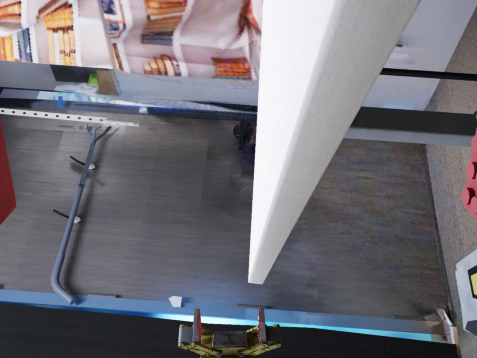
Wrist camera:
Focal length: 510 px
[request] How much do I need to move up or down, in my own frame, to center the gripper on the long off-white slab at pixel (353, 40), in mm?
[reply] Up by 12 mm
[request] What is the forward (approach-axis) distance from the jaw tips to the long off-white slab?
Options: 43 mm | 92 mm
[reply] 43 mm
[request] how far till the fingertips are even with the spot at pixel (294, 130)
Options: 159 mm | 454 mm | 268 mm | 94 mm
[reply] 94 mm
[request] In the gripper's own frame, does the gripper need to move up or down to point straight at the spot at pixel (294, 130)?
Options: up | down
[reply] down
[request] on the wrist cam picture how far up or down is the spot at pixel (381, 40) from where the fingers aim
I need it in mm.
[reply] Up by 12 mm
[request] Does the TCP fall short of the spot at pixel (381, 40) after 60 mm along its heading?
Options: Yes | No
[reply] No
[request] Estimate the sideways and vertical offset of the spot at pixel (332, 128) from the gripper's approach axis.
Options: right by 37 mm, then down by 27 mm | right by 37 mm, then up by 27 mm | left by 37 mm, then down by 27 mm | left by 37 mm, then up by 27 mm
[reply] right by 37 mm, then down by 27 mm
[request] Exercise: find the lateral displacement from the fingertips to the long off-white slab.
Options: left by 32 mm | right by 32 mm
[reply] right by 32 mm
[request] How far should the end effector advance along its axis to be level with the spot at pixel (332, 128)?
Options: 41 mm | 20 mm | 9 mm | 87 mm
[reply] 87 mm
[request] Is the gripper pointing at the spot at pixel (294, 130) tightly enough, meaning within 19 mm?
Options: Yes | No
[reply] No
